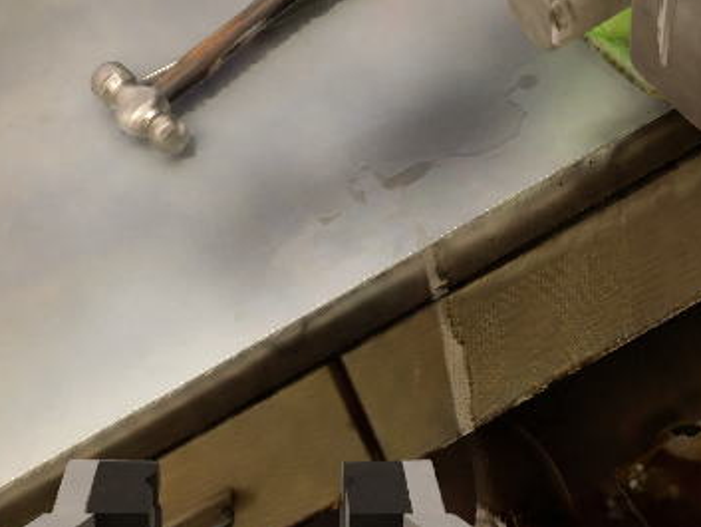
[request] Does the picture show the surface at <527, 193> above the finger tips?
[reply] Yes.
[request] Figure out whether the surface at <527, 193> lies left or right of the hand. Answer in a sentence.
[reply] The surface at <527, 193> lies to the gripper's right.
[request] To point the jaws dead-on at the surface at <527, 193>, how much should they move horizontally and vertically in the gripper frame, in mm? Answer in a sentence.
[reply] In the gripper's frame, pointing the fingers straight at the surface at <527, 193> calls for a shift of 146 millimeters to the right and 88 millimeters down.
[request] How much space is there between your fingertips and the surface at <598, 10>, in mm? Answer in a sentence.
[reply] The straight-line distance between the gripper tips and the surface at <598, 10> is 248 millimeters.
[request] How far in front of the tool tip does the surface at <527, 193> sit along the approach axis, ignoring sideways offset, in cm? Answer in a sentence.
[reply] The approach depth from the fingertips to the surface at <527, 193> is about 41.6 centimeters.
